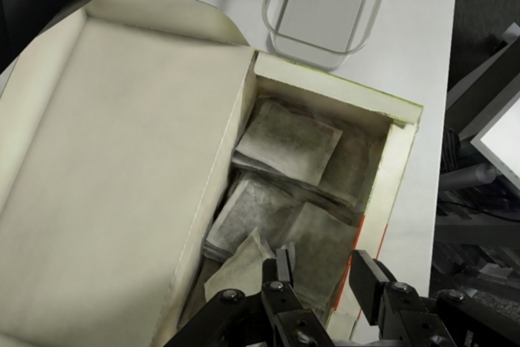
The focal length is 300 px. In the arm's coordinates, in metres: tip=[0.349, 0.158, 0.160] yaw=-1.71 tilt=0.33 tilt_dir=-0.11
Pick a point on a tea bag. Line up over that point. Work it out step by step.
Tea bag: at (299, 143)
Spot straight below the gripper: (299, 250)
Offset right in the picture ≈ 0.001 m
Offset up in the picture ≈ 0.093 m
Picture right, in the arm's axes = (cos(yaw), sin(yaw)) = (cos(-1.71), sin(-1.71)) = (-0.139, -0.990)
Picture up, in the arm's axes = (-sin(yaw), cos(yaw)) = (0.990, -0.139)
Move = offset right · picture right + offset up · picture up = 0.001 · (-0.139, -0.990) + 0.093 · (0.990, -0.139) = (0.092, -0.014) m
New position = tip + move = (0.349, 0.158) + (0.092, -0.014) = (0.441, 0.144) m
Distance to move = √(0.092² + (-0.014)²) = 0.093 m
Lined up before the move (within 0.02 m)? 0.093 ≥ 0.02, so no
